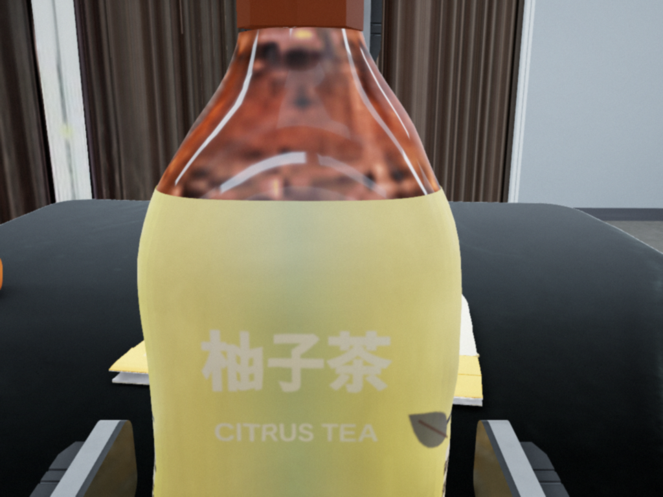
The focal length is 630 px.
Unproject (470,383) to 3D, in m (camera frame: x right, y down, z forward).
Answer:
(0.078, 0.076, 0.352)

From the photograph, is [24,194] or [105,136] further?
[105,136]

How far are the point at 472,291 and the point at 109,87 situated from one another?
0.65 meters

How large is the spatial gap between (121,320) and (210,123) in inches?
14.89

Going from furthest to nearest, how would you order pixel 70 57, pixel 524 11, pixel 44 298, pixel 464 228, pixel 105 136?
pixel 524 11 > pixel 105 136 > pixel 70 57 > pixel 464 228 > pixel 44 298

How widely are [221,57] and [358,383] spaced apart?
1.04m

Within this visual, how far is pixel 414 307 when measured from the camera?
0.11 m

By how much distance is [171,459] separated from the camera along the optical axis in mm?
119

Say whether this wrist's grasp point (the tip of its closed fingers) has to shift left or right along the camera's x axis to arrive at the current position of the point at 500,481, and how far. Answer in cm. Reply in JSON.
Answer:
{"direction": "right", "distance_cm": 4.3}

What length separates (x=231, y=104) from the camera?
0.11 meters

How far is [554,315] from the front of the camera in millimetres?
471

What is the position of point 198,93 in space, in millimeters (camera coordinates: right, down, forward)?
(-222, -259, 1051)

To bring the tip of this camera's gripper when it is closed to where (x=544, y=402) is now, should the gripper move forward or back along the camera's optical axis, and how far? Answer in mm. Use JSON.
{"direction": "forward", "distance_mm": 184}

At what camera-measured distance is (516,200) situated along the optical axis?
1.47 metres

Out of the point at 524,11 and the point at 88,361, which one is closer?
the point at 88,361

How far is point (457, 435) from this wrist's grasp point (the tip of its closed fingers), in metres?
0.17

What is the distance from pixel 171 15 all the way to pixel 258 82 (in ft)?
3.16

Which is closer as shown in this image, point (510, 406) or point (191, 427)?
point (191, 427)

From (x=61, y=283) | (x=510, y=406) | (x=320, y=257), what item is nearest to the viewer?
(x=320, y=257)

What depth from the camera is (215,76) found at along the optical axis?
107.5cm

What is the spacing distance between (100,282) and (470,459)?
1.195 ft

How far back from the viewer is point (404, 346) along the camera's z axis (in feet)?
0.36

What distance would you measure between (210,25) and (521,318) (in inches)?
31.24

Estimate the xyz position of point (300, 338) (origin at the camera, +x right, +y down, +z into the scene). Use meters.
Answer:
(-0.005, 0.016, 0.109)

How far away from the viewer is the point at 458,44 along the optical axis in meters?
1.31

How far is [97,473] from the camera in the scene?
0.436ft

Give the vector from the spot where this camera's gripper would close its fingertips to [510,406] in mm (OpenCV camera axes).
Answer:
(104, 37, 180)
